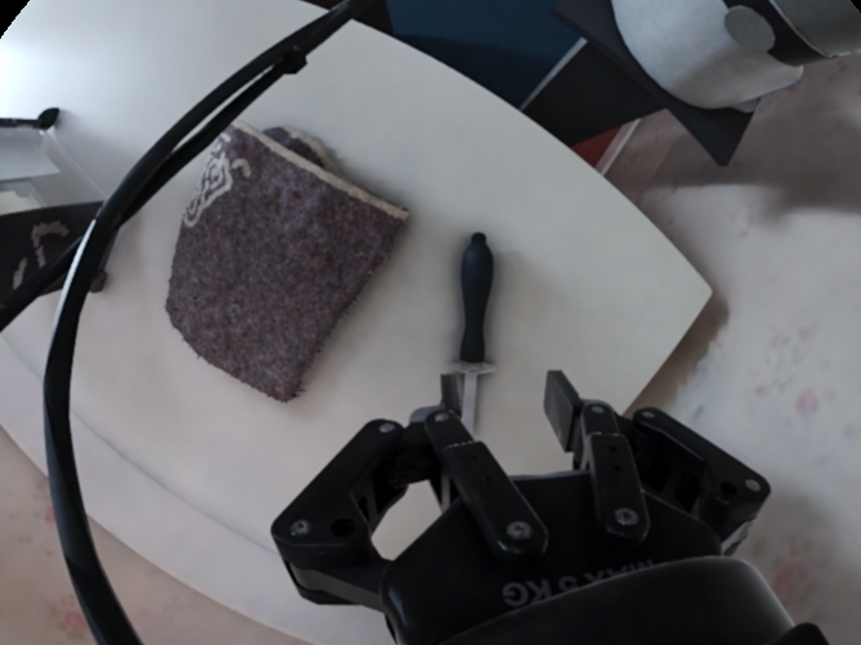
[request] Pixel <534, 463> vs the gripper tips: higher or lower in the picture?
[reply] lower
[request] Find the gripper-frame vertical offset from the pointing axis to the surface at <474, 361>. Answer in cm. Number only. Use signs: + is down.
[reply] 3.2
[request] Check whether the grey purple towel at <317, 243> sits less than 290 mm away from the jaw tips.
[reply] yep
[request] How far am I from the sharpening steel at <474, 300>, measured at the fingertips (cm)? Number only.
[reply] 11.3
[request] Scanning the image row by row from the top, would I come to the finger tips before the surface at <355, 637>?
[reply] yep
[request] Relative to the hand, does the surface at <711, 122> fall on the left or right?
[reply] right
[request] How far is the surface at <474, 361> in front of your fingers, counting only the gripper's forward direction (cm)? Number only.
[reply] 11.4
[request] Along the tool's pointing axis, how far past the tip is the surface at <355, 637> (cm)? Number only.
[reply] 5.9
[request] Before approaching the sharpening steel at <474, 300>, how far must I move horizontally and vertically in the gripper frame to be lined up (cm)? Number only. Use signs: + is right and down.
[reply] -0.2, -1.7
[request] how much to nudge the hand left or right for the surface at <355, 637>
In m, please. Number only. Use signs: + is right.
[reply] -0.133
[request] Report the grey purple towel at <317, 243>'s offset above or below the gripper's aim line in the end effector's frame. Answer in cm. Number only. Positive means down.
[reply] -6.2
